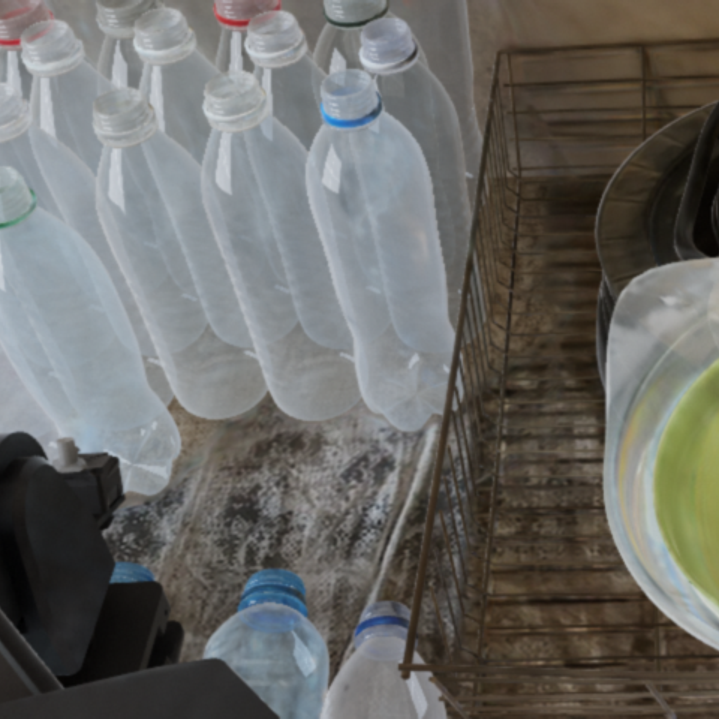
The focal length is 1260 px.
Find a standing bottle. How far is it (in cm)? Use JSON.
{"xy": [358, 187], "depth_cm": 61.2}
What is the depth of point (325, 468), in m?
0.734
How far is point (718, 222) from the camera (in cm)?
68.8
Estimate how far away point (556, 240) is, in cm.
86.0
